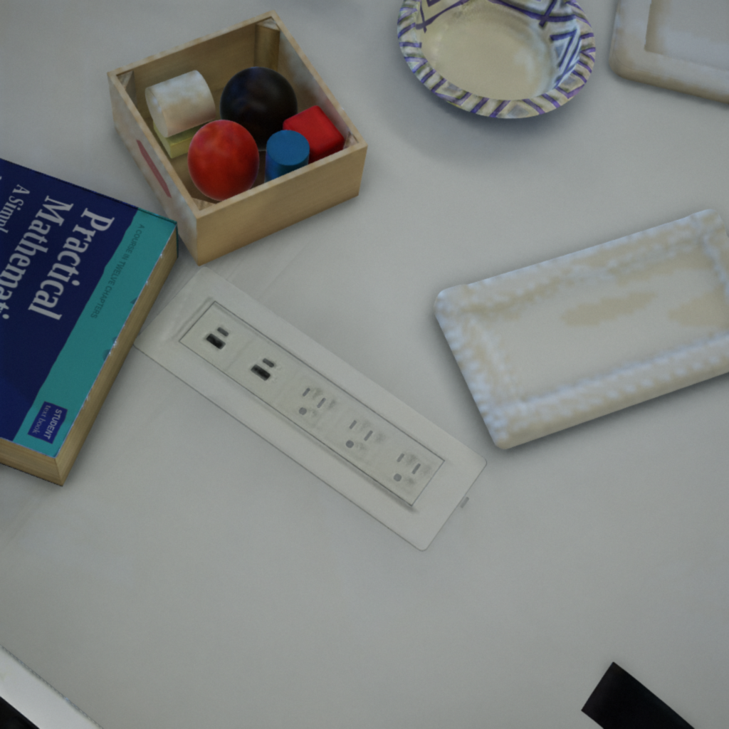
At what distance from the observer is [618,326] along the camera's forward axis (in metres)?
0.807

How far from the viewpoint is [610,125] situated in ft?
2.964

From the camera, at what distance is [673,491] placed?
2.555ft

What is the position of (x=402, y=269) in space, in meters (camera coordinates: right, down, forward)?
(0.027, -0.067, 0.829)

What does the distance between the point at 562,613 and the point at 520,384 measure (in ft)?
0.495

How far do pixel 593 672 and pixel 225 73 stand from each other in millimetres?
493

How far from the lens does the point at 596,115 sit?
2.973ft

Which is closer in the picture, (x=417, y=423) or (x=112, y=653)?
(x=112, y=653)

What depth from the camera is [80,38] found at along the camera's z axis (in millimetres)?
884

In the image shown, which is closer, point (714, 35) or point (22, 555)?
point (22, 555)

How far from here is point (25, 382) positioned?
28.08 inches

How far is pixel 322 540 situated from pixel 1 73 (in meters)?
0.425

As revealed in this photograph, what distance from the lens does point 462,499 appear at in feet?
2.494

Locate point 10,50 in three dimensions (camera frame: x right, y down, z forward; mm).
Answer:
(-265, -234, 873)

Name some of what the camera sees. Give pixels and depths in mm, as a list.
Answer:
- short white cylinder (174, 110): 803 mm
- red ball (223, 171): 789 mm

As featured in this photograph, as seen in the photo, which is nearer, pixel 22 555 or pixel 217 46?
pixel 22 555

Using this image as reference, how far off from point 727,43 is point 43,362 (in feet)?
1.964

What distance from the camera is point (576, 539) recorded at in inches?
29.80
